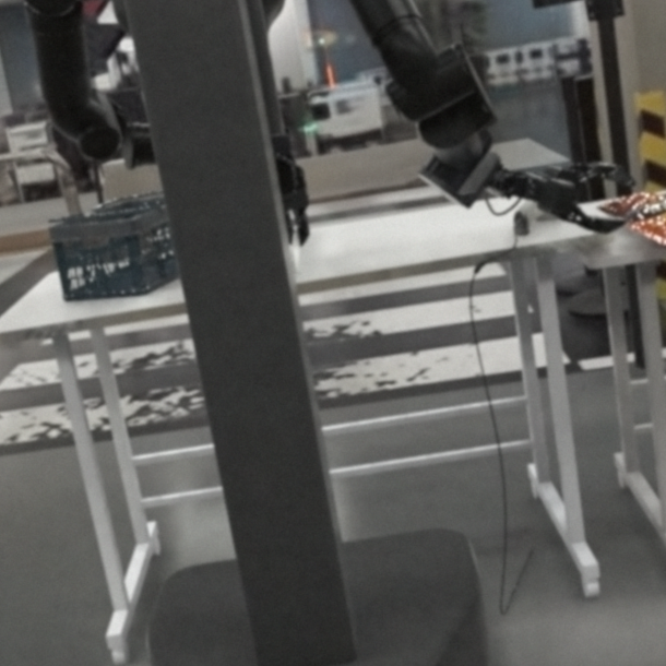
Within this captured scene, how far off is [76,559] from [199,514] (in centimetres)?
34.8

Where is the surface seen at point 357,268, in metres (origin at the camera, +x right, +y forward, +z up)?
(0.047, 2.101, 0.124)

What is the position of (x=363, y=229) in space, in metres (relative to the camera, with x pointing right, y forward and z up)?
(0.068, 2.510, 0.235)

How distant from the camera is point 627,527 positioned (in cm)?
255.4

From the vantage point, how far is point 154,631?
185.3 centimetres

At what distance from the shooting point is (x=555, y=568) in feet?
7.949

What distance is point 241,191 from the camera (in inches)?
58.74

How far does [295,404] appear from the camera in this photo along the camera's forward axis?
155.9 cm

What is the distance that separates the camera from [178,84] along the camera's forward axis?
57.48 inches

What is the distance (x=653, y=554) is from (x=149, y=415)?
80.43 inches

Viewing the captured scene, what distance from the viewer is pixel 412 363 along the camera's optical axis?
4.062m

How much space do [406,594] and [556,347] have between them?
653 millimetres

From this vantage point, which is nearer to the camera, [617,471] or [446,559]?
[446,559]

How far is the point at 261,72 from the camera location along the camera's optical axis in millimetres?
1607

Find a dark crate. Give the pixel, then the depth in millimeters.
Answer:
[138,270], 2155 millimeters

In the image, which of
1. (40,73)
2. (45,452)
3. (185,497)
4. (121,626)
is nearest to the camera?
(40,73)

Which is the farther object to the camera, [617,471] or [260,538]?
[617,471]

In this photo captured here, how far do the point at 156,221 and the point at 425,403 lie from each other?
1604 mm
